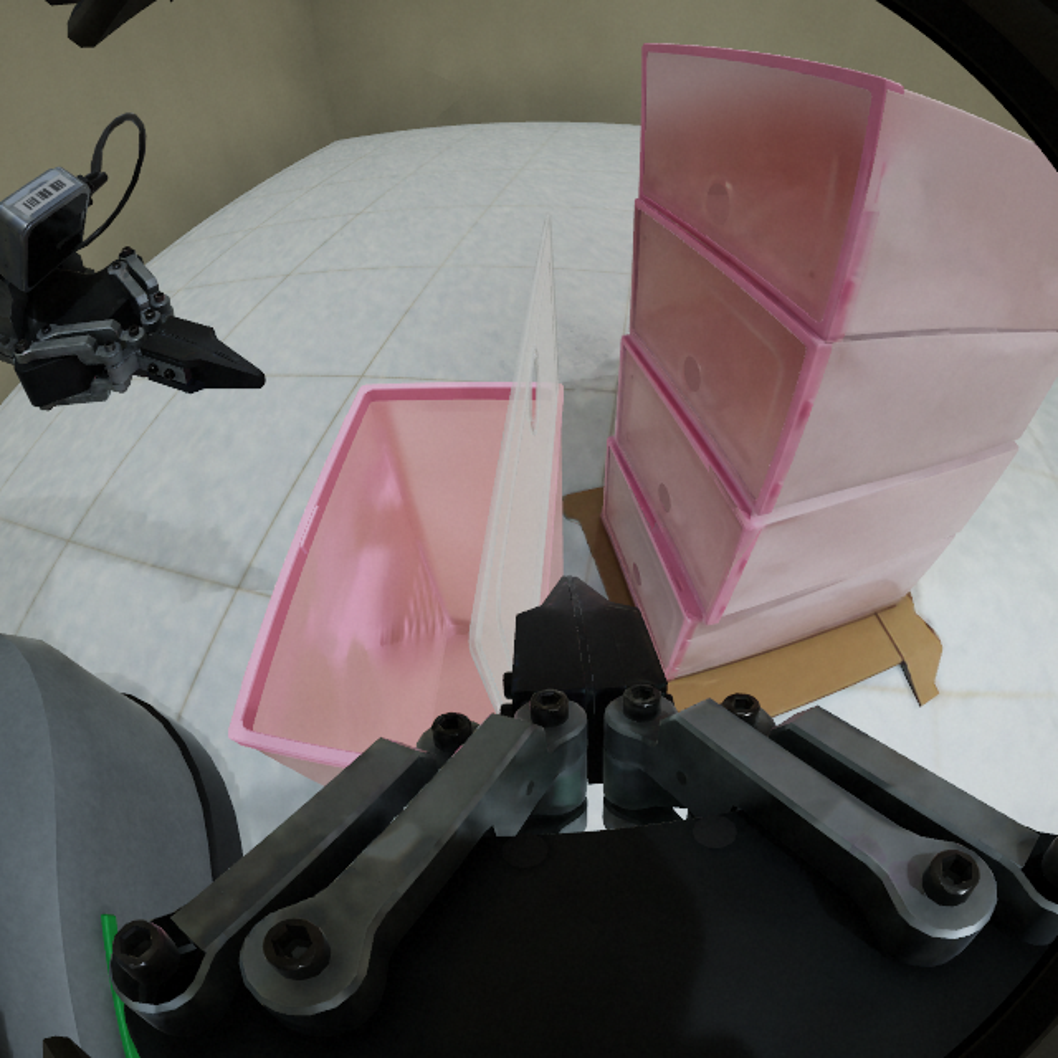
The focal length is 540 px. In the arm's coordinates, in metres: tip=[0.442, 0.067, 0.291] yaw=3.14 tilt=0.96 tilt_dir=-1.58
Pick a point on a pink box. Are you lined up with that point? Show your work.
Pink box: at (805, 159)
Where the gripper would land, going straight down: (563, 794)
Gap right in the image ≈ 0.112 m
Gap up in the image ≈ 0.142 m
Image right, in the arm's axes = (cos(yaw), sin(yaw)) = (cos(3.14), sin(3.14)) = (-1.000, 0.002)
Image up, in the arm's axes = (-sin(yaw), cos(yaw)) = (-0.002, -1.000)
Move = gap right * image right + gap up * image up = 0.112 * (-1.000, 0.002) + 0.142 * (-0.002, -1.000) = (-0.112, -0.142) m
Target = tip + move = (0.442, 0.067) + (-0.112, -0.142) = (0.330, -0.075) m
Length of the move = sqrt((-0.112)^2 + (-0.142)^2) = 0.181 m
Lined up (within 0.02 m)? 0.181 >= 0.02, so no
